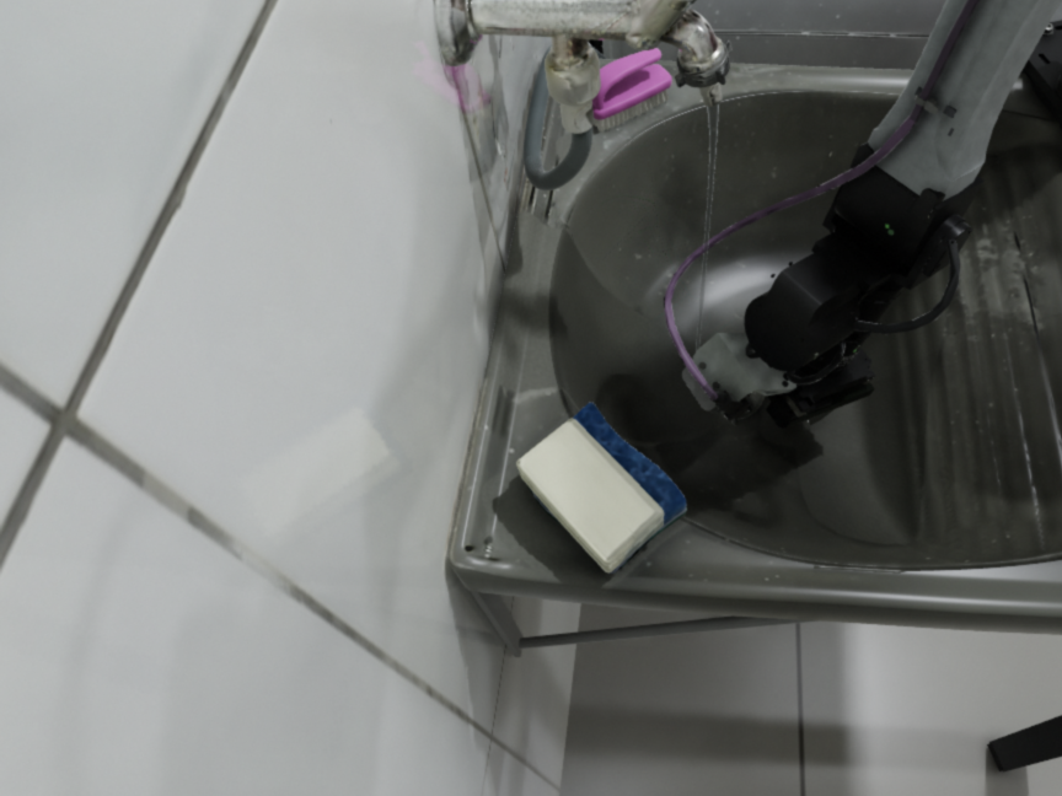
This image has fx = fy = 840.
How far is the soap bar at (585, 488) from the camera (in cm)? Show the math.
Real size ≈ 9.4 cm
Endpoints: (542, 440), (638, 546)
Size in the image = √((638 − 542)² + (546 − 440)²) = 143 px
Distance = focal length × real size / size in the image = 840 × 9.4 / 143 = 55.2 cm
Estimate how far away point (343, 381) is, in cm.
36.6
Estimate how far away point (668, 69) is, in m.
0.81
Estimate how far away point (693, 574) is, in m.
0.55
